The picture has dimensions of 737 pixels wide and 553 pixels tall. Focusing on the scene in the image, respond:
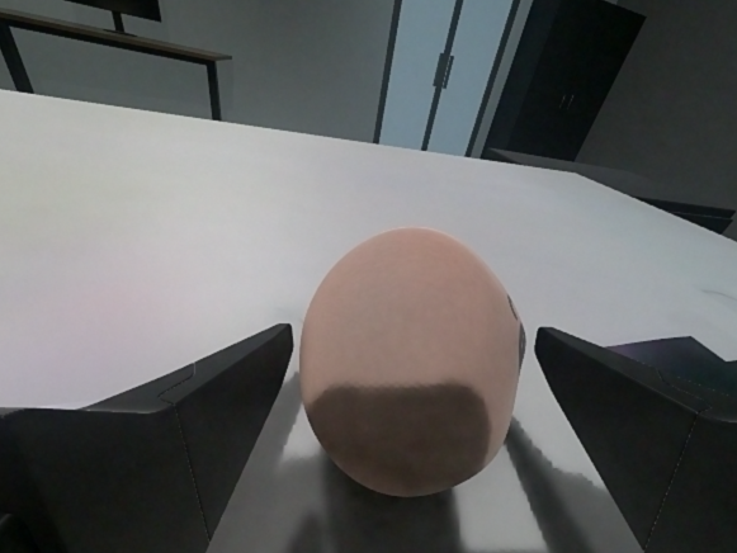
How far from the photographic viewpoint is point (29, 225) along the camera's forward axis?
212 millimetres

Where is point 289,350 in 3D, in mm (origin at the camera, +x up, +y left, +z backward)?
(-25, 26, -108)

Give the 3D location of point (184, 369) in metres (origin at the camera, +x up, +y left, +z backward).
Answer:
(-0.021, 0.041, -0.074)

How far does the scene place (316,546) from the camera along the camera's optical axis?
97 millimetres

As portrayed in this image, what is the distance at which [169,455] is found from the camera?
0.195 ft

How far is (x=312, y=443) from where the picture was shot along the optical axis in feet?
0.398

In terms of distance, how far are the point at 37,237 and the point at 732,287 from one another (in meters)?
0.611

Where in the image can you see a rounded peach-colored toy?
(431, 369)

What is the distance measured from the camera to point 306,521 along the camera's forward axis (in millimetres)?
101

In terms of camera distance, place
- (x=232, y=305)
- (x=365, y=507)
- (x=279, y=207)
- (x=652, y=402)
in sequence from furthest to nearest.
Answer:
(x=279, y=207), (x=232, y=305), (x=365, y=507), (x=652, y=402)

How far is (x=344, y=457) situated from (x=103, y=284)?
0.563ft

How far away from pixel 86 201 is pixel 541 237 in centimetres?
42.1

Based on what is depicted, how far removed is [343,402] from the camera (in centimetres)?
7.8

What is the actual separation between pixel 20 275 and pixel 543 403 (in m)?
0.277

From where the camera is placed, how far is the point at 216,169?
34.8 cm

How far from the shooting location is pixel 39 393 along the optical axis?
0.125 m

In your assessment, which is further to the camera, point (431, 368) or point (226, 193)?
point (226, 193)

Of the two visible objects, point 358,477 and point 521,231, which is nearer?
point 358,477
